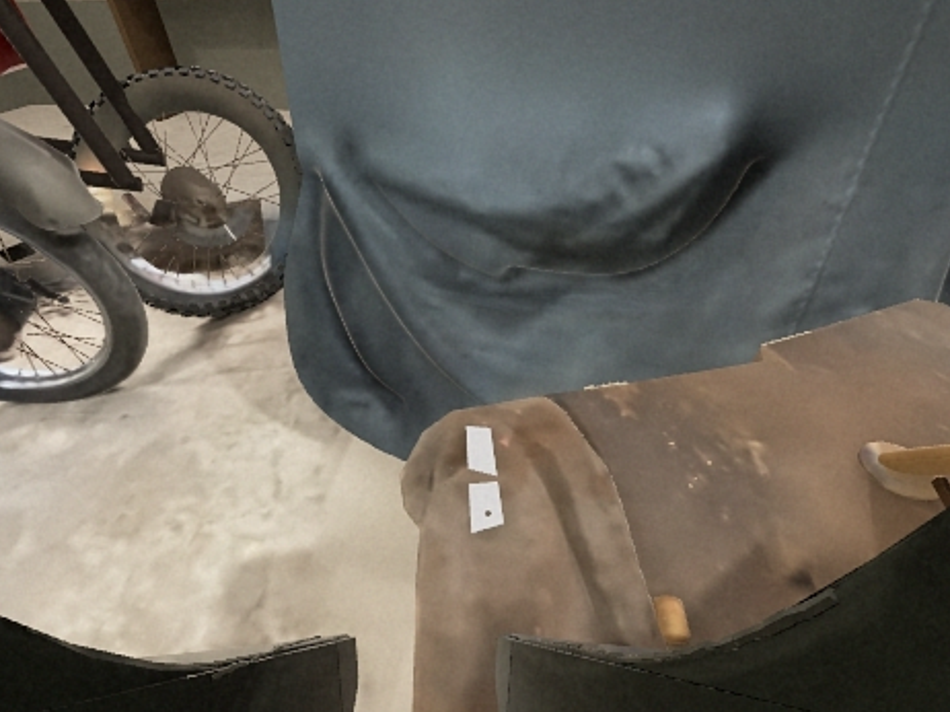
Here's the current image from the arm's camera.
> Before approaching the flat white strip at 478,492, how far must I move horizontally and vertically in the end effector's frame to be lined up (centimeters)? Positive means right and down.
2.5, 4.9
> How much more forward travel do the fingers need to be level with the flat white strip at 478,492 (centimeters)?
15.0
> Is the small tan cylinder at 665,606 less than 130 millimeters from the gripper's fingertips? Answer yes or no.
no
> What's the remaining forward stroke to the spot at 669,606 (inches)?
4.0
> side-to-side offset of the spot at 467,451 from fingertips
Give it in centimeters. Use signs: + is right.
2.1
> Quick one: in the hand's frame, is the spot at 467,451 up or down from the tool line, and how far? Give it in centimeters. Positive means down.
3.5
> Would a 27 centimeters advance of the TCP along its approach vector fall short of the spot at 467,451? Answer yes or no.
no
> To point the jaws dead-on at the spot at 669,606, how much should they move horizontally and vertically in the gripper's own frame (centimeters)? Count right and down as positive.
11.0, 8.2
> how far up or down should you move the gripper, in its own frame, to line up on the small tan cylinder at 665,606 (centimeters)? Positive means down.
8.2
